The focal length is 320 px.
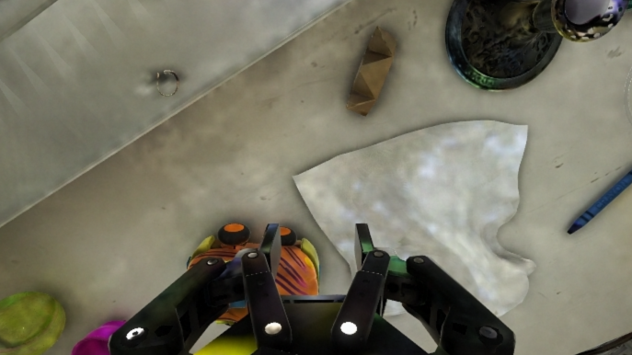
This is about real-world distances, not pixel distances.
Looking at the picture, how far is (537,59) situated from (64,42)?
1.109ft

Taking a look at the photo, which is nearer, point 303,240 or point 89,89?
point 89,89

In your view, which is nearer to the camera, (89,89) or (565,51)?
(89,89)

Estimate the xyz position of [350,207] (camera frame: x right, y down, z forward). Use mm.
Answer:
(32, 28, 295)

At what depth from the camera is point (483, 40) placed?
0.805 feet

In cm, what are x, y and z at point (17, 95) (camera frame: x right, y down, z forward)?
(-18.8, -5.2, 21.0)

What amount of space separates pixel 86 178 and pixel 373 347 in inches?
12.01

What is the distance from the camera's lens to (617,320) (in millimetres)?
321

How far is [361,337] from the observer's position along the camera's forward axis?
0.101 m

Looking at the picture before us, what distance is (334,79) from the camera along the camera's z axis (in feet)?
0.884

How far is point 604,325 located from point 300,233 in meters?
0.333

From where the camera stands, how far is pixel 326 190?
29.0cm

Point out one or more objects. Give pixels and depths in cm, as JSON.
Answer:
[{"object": "dark candlestick", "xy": [578, 10], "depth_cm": 19.1}, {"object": "yellow-green tennis ball", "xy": [4, 327], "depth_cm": 28.1}, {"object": "blue crayon", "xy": [615, 189], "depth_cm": 27.8}, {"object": "wooden block", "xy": [379, 64], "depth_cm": 24.5}]

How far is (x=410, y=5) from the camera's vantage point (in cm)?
25.3

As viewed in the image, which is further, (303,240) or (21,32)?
(303,240)

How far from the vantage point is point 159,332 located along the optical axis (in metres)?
0.113

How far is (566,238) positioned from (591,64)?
6.18 inches

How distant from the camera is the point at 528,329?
0.327m
